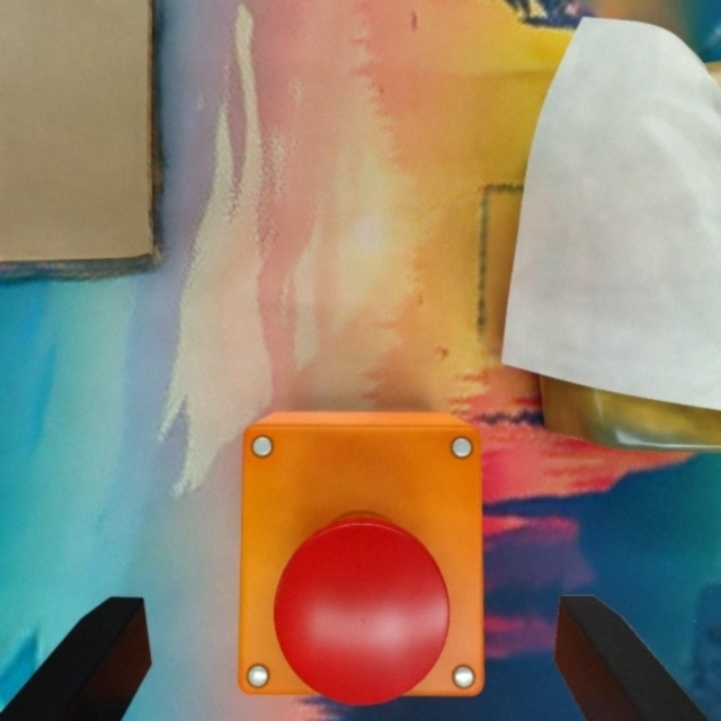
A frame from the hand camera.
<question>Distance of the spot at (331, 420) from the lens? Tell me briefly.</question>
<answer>About 107 mm from the camera.</answer>
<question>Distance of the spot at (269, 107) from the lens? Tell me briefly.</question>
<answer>About 168 mm from the camera.</answer>
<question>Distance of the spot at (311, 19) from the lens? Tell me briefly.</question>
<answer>About 171 mm from the camera.</answer>
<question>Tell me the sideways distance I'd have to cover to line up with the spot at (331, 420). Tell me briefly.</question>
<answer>Approximately 9 mm to the left.</answer>
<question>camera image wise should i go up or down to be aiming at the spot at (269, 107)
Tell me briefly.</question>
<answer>Go up to aim at the spot at (269, 107).</answer>
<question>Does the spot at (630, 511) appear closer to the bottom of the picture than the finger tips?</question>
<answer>No.</answer>
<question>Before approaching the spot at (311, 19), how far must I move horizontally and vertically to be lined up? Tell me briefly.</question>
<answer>Move 25 mm to the left and 208 mm up to align with the spot at (311, 19).</answer>
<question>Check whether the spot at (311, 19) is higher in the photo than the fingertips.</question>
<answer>Yes.</answer>
